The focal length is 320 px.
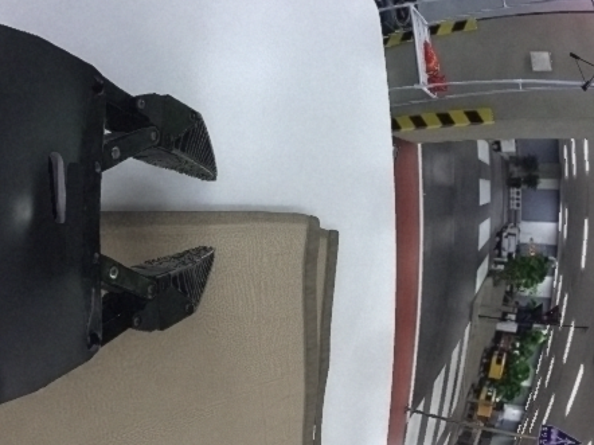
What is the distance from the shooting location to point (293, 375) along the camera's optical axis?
0.932 feet

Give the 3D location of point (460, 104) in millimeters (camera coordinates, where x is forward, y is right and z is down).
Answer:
(1682, 994, -739)

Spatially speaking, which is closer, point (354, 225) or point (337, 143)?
point (337, 143)

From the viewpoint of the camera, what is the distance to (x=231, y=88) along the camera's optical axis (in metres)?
0.236

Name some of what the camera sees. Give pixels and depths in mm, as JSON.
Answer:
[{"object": "rack", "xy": [418, 34], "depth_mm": 1527}, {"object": "snack bag", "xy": [430, 57], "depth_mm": 1541}]

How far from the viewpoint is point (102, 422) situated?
151mm

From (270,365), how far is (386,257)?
0.250m

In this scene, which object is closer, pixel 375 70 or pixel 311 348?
pixel 311 348

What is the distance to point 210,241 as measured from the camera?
8.69 inches

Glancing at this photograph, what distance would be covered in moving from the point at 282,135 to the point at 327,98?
0.282ft

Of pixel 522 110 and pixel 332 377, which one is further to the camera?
pixel 522 110

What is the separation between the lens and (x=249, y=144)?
25.3cm

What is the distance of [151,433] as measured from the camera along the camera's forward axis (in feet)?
0.578

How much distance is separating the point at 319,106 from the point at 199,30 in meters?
0.151

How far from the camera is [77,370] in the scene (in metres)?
0.145

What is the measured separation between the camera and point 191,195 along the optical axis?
0.709 feet

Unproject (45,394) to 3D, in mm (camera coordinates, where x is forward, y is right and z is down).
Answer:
(126, -151, 98)

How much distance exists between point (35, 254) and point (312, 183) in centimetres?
27.5
